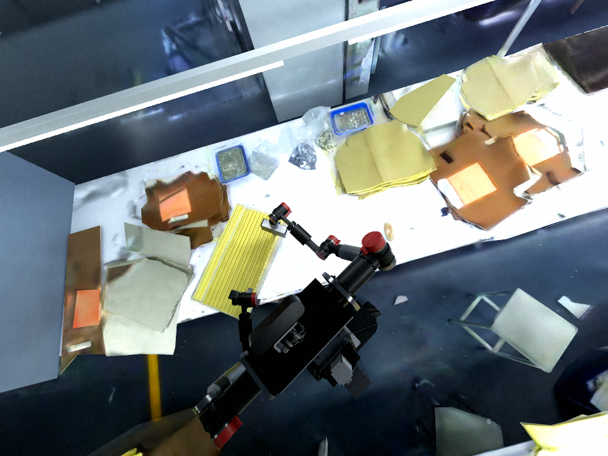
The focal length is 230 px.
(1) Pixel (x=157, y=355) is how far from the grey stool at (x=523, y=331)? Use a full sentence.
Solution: Between the grey stool at (x=523, y=331) and pixel (x=157, y=355), the distance is 9.0 feet.
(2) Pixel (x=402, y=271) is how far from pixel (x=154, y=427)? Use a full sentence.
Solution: Between pixel (x=154, y=427) and pixel (x=402, y=271), the distance is 7.4 feet.
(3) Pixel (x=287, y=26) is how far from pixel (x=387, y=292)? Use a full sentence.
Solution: Between pixel (x=387, y=292) and pixel (x=287, y=26), the distance is 7.7 feet.
